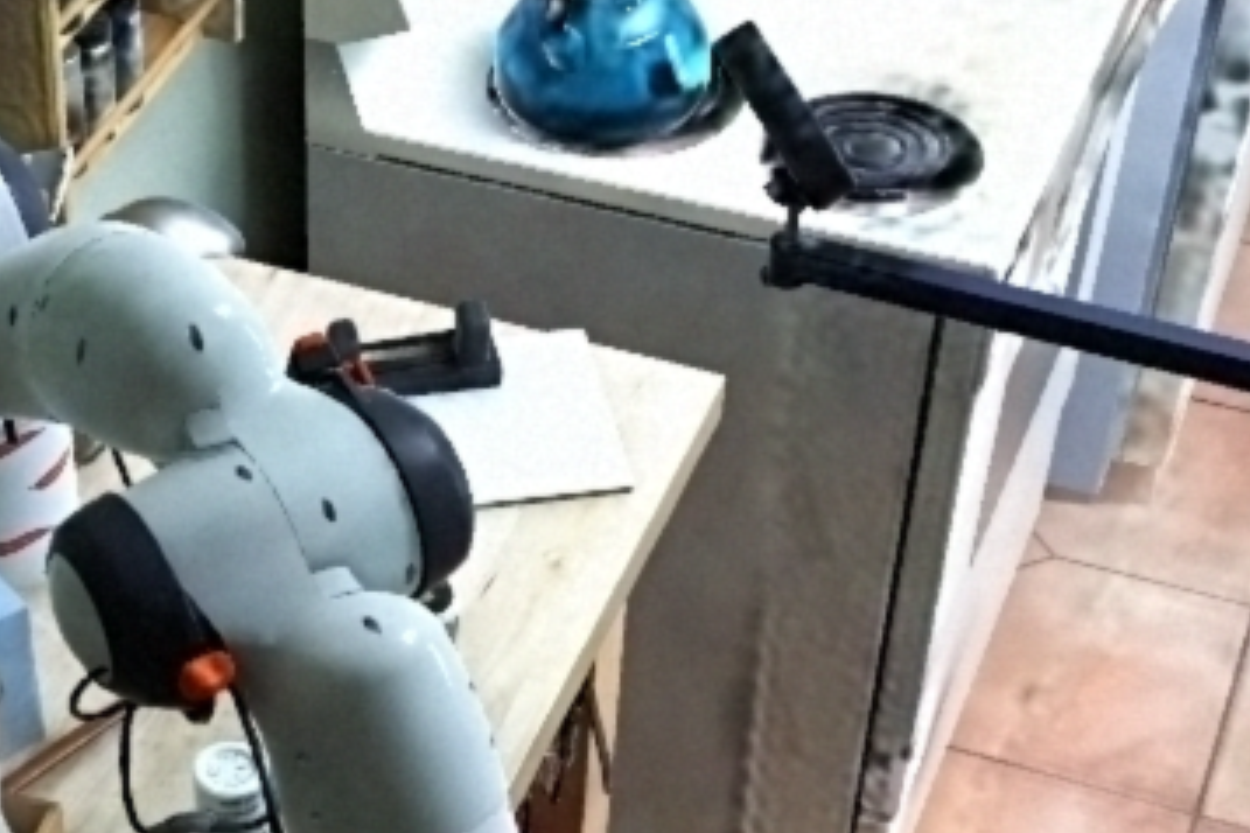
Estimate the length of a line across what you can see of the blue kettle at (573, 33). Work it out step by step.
Actual size ≈ 18.4 cm
Opposite edges: (498, 33), (707, 33)
Size in the image = 707 - 498 = 209 px
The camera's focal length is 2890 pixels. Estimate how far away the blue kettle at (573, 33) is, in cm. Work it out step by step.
Depth = focal length × actual size / size in the image = 2890 × 18.4 / 209 = 254.4 cm
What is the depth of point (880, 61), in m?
2.649
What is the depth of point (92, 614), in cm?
138.4
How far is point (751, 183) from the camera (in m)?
2.521
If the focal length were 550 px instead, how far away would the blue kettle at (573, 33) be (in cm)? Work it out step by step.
Depth = focal length × actual size / size in the image = 550 × 18.4 / 209 = 48.4 cm
